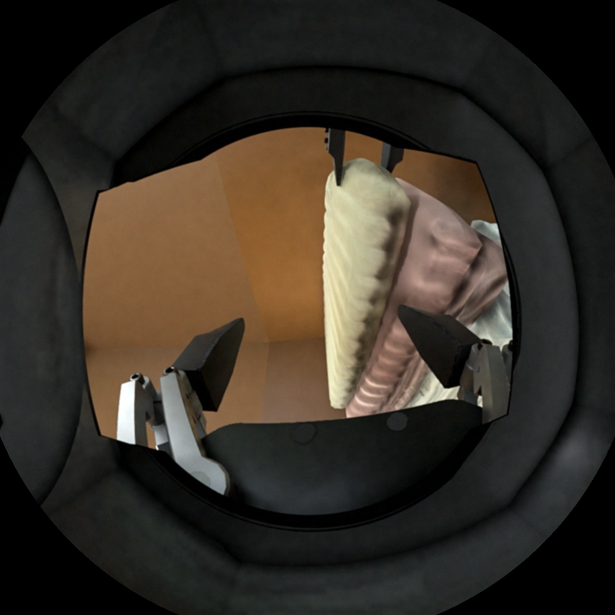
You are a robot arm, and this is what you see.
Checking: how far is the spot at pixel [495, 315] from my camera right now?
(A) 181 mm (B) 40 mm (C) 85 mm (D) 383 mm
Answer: A
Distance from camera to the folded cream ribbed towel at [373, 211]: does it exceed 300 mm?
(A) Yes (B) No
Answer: B
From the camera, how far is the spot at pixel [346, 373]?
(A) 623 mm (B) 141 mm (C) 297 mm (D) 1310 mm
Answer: C
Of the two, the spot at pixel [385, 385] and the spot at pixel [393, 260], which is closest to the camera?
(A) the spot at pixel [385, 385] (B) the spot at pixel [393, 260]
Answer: B
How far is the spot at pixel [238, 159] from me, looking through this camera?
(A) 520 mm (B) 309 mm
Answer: B
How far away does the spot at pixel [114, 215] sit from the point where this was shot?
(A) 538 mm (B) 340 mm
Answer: B
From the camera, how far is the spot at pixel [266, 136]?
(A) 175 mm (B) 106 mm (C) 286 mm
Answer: C
